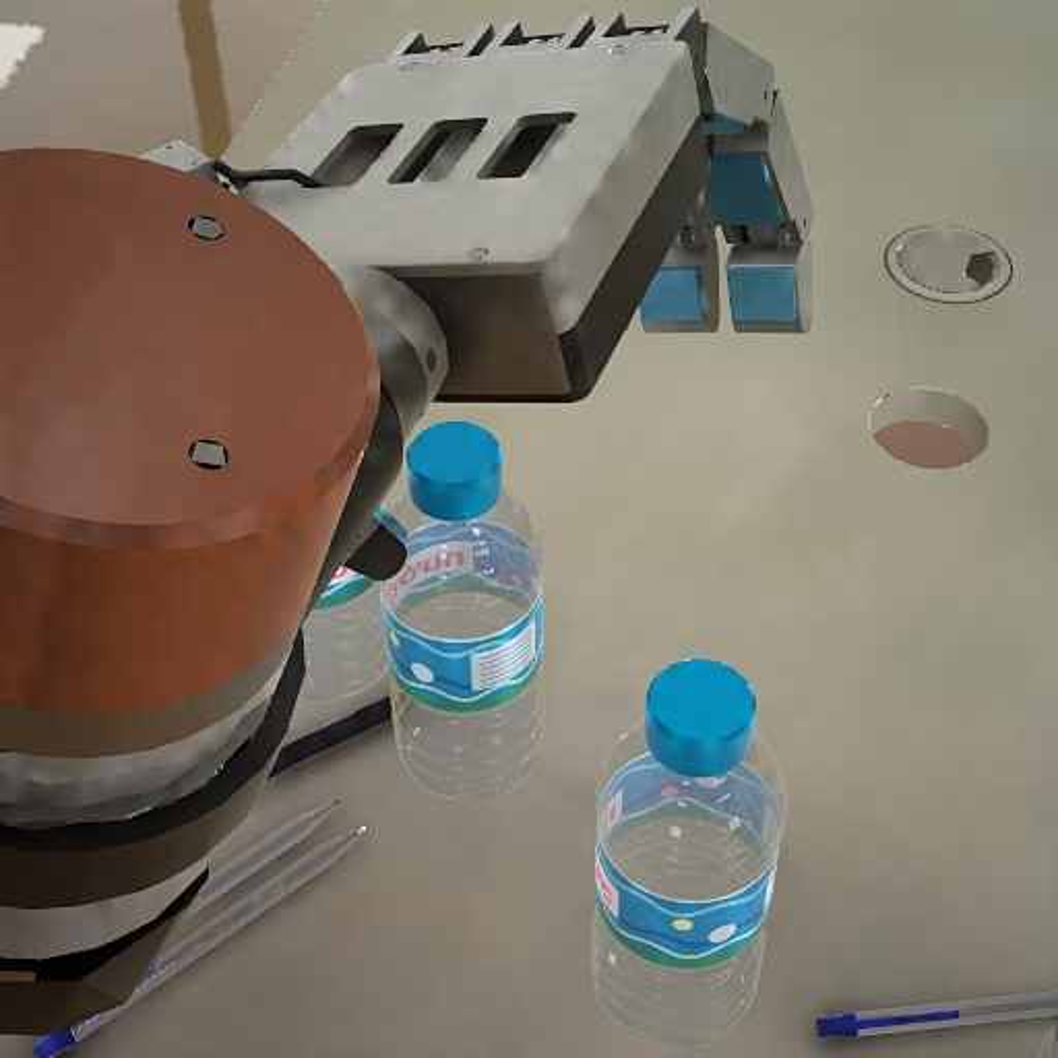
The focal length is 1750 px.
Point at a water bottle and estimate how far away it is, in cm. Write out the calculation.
Pixel: (478, 720)
Endpoints: (386, 643), (543, 640)
Size in pixels = √((543 - 386)² + (643 - 640)²) = 157 px
Actual size ≈ 5.5 cm
Distance from the camera = focal length × actual size / size in pixels = 1750 × 5.5 / 157 = 61.3 cm
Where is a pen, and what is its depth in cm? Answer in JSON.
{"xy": [151, 978], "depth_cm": 61.2}
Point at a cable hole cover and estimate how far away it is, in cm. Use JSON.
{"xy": [953, 253], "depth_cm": 89.5}
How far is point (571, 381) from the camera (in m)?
0.396
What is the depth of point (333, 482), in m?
0.211
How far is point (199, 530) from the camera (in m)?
0.199
